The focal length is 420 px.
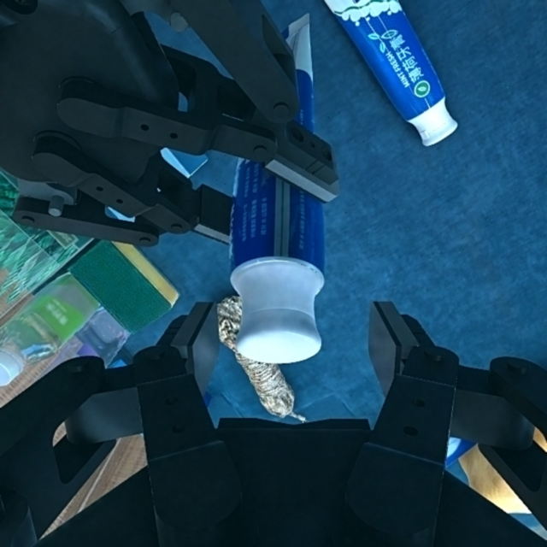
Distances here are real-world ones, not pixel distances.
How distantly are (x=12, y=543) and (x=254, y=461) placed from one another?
1.62 inches

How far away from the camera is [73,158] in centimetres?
14.1

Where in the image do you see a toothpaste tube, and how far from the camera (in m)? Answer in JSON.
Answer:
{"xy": [390, 32], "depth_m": 0.339}

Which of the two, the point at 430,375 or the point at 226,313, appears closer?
the point at 430,375

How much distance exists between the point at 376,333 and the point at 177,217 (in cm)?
9.6

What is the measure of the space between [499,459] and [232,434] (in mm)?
66

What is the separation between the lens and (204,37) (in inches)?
4.39

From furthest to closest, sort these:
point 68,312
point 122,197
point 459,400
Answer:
point 68,312
point 122,197
point 459,400

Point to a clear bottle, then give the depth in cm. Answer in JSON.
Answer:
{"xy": [53, 322], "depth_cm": 43.3}

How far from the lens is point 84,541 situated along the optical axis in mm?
61

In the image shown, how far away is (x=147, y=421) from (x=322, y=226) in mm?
116

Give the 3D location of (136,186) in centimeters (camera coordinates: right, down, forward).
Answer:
(-5.5, -3.5, 16.8)

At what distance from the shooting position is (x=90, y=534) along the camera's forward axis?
0.062m

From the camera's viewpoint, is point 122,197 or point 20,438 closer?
point 20,438

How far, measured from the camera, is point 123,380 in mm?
110

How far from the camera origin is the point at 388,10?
1.104 feet

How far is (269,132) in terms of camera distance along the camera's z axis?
0.146m

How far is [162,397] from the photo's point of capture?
0.278ft

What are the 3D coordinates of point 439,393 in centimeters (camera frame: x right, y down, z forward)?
(3.3, 2.4, 8.4)
